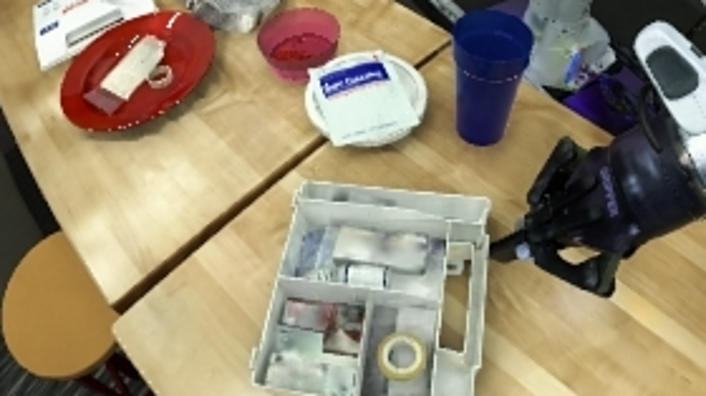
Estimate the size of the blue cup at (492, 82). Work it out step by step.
Physical size ≈ 15.7 cm
Edge pixels: (492, 10), (492, 143)
Apparent size = 143 − 10 = 133 px
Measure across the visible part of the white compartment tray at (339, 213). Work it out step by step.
Physical size ≈ 20.6 cm
Edge pixels: (275, 289), (484, 310)
Apparent size = √((484 − 275)² + (310 − 289)²) = 210 px
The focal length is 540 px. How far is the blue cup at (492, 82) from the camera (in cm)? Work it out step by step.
Depth = focal length × physical size / apparent size = 540 × 15.7 / 133 = 63.7 cm
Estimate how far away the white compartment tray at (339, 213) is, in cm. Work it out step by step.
Depth = focal length × physical size / apparent size = 540 × 20.6 / 210 = 53.0 cm
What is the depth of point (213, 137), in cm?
67.2
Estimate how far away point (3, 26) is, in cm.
87.9
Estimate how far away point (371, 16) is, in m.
0.802
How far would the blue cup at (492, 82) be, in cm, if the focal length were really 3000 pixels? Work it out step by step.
Depth = focal length × physical size / apparent size = 3000 × 15.7 / 133 = 354.1 cm
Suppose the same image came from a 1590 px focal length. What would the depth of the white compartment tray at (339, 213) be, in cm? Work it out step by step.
Depth = focal length × physical size / apparent size = 1590 × 20.6 / 210 = 156.0 cm
